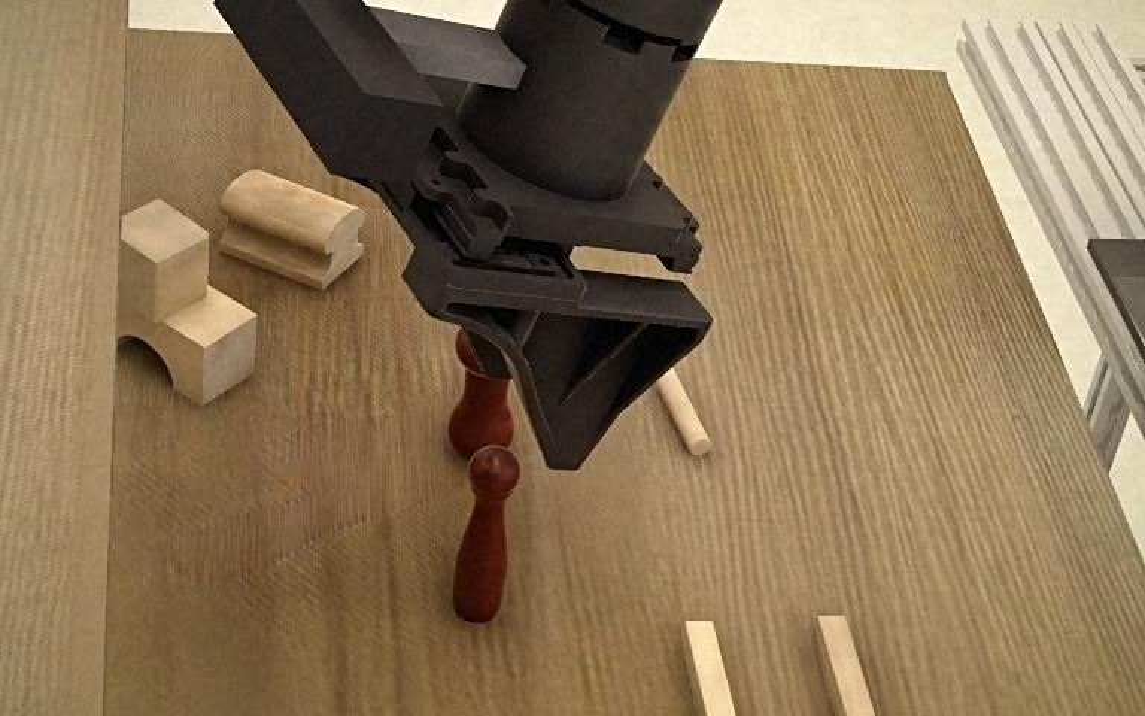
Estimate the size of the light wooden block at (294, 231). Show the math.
Actual size ≈ 6.2 cm
Endpoints: (219, 203), (359, 256)
Size in the image = sqrt((359 - 219)^2 + (256 - 203)^2) = 150 px
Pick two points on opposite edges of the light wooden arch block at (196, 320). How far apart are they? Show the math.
Actual size ≈ 3.5 cm
Endpoints: (168, 366), (216, 290)
Size in the image = sqrt((216 - 168)^2 + (366 - 290)^2) = 90 px
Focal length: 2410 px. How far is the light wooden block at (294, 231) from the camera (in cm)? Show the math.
Depth = focal length * actual size / size in the image = 2410 * 6.2 / 150 = 99.6 cm
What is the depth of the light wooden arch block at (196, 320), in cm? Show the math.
Depth = focal length * actual size / size in the image = 2410 * 3.5 / 90 = 93.7 cm
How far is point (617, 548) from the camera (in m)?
0.883
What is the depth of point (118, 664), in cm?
80.7
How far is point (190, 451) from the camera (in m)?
0.896
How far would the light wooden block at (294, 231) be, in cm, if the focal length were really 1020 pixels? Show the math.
Depth = focal length * actual size / size in the image = 1020 * 6.2 / 150 = 42.2 cm
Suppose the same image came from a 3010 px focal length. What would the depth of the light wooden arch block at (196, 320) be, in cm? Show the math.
Depth = focal length * actual size / size in the image = 3010 * 3.5 / 90 = 117.1 cm
